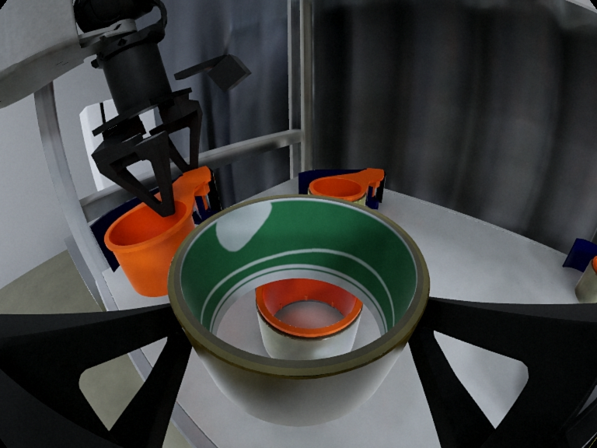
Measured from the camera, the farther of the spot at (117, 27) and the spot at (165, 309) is the spot at (117, 27).
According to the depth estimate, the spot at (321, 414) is 2.5 in from the camera.
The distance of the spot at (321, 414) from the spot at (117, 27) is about 11.8 in.
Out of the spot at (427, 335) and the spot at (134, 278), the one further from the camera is the spot at (134, 278).
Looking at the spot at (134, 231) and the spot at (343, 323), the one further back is the spot at (134, 231).
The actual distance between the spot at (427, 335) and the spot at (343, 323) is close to 3.5 in.
